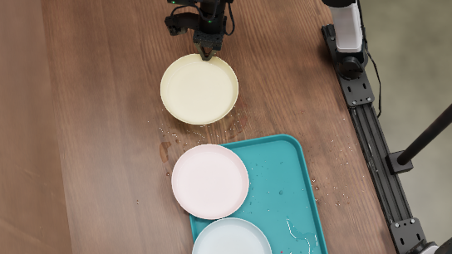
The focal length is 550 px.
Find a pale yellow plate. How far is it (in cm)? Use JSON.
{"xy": [203, 84], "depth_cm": 130.3}
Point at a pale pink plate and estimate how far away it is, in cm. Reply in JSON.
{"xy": [205, 188], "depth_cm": 129.8}
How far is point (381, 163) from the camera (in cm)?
133.1
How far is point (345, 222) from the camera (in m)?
1.295
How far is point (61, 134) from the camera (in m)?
1.361
